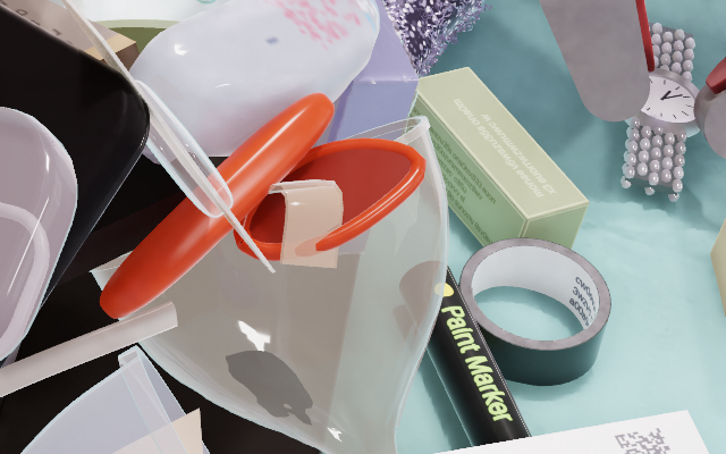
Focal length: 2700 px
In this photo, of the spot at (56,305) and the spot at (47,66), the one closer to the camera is the spot at (47,66).
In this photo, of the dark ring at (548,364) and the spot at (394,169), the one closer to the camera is the spot at (394,169).
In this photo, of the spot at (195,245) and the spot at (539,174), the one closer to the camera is the spot at (195,245).
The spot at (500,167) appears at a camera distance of 27.8 inches.
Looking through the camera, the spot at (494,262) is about 27.4 inches away.
